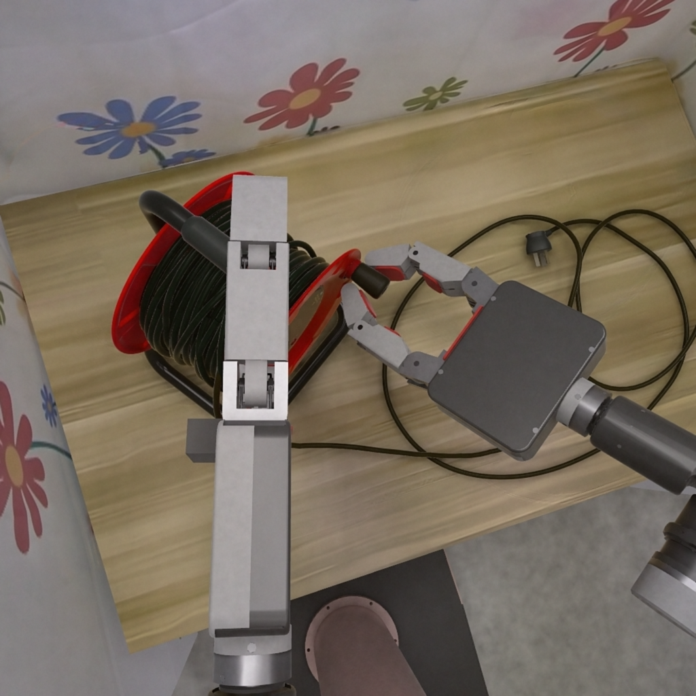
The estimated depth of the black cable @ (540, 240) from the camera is 88.5 cm.
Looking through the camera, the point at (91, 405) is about 81.3 cm away.
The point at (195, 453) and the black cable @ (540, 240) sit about 65.5 cm from each other.
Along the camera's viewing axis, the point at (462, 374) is 59.8 cm out.
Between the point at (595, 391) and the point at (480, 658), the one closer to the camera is the point at (595, 391).
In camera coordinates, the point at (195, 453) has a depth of 38.7 cm.
